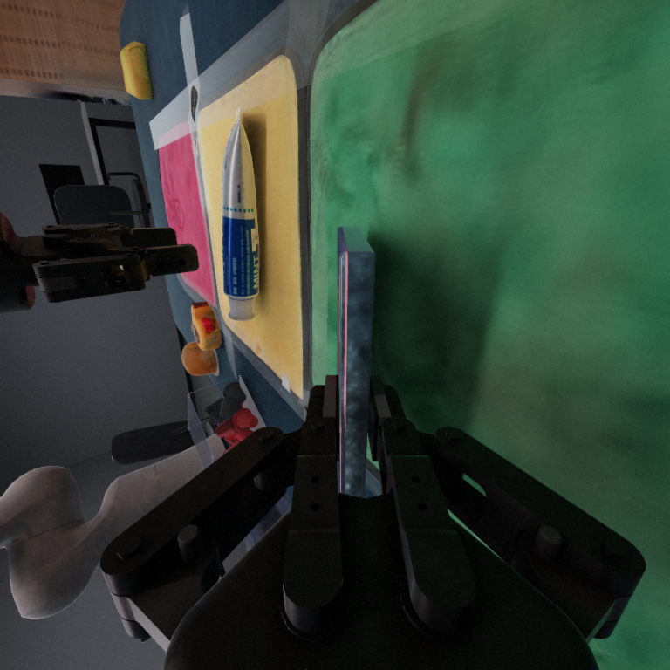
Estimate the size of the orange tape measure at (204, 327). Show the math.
Actual span ≈ 8.8 cm
Endpoints: (197, 301), (211, 349)
Apparent span = √((211 − 197)² + (349 − 301)²) = 50 px
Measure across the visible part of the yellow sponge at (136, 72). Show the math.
Actual span ≈ 9.9 cm
Endpoints: (131, 42), (141, 99)
Apparent span = √((141 − 131)² + (99 − 42)²) = 58 px
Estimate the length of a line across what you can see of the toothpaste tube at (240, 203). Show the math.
Actual span ≈ 3.2 cm
Endpoints: (221, 203), (256, 203)
Apparent span = 256 − 221 = 35 px
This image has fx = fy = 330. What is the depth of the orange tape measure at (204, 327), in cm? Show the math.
Depth = focal length × actual span / apparent span = 330 × 8.8 / 50 = 58.1 cm
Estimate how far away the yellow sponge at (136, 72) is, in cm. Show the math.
Depth = focal length × actual span / apparent span = 330 × 9.9 / 58 = 56.3 cm
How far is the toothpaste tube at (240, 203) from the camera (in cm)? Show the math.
Depth = focal length × actual span / apparent span = 330 × 3.2 / 35 = 30.2 cm
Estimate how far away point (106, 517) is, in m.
0.627
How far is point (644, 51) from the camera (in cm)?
9.4
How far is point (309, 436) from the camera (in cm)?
11.7
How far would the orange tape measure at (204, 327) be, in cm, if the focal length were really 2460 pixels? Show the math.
Depth = focal length × actual span / apparent span = 2460 × 8.8 / 50 = 433.0 cm
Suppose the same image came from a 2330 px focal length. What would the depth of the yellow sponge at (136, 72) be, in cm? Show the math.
Depth = focal length × actual span / apparent span = 2330 × 9.9 / 58 = 397.7 cm
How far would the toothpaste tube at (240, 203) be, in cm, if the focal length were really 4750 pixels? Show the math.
Depth = focal length × actual span / apparent span = 4750 × 3.2 / 35 = 434.3 cm
